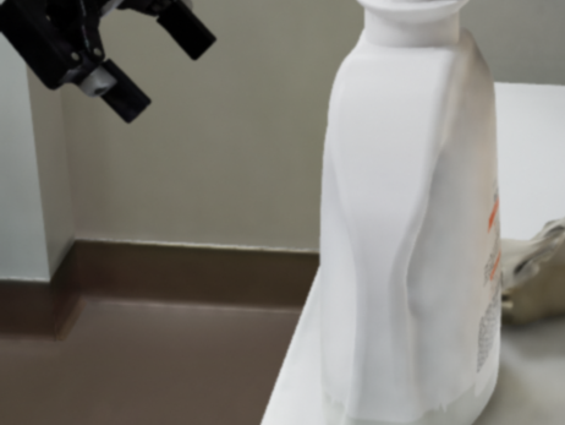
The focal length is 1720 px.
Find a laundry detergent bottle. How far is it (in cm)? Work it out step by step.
Position in the image: (423, 109)
Opposite edges: (320, 224), (500, 224)
Size in pixels = 500 - 320 = 180 px
Actual size ≈ 11.1 cm
Distance = focal length * actual size / size in pixels = 1720 * 11.1 / 180 = 106.1 cm
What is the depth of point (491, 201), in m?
1.048
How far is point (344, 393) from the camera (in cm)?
105.3
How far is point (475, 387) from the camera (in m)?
1.074
